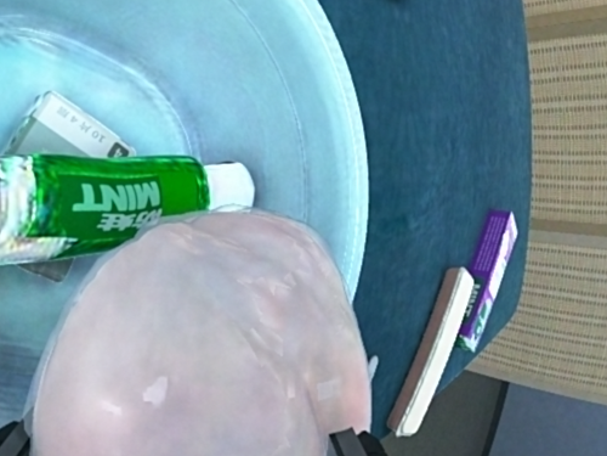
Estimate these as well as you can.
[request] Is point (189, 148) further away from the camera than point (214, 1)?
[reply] Yes
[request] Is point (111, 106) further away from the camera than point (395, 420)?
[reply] No
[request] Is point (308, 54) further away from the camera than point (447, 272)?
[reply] No
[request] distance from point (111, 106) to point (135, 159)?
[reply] Around 4.7 centimeters, point to point.
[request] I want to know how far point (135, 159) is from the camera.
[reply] 17.3 centimeters.
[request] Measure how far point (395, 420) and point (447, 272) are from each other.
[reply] Straight line: 17.6 centimeters.
